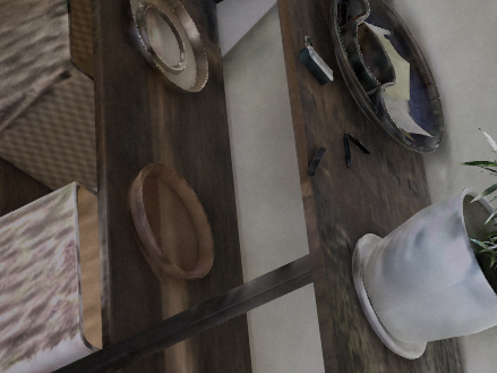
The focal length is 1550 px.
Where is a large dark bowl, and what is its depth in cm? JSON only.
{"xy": [380, 76], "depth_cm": 221.4}
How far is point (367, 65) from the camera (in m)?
2.228
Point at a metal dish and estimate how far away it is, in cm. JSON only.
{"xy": [161, 14], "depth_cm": 250.8}
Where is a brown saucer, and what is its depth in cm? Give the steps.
Pixel: (176, 208)
Endpoints: (143, 167), (199, 278)
Apparent span = sqrt((199 - 143)^2 + (278 - 167)^2) = 124 px
True span: about 17.8 cm
Distance = focal length * true span / apparent span = 1550 * 17.8 / 124 = 222.5 cm
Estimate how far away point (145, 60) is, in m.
2.390
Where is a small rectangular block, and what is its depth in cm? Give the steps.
Pixel: (317, 62)
Endpoints: (303, 47), (327, 82)
Apparent span = sqrt((327 - 303)^2 + (82 - 47)^2) = 42 px
True span: about 5.8 cm
Distance = focal length * true span / apparent span = 1550 * 5.8 / 42 = 214.0 cm
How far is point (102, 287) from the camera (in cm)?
204.9
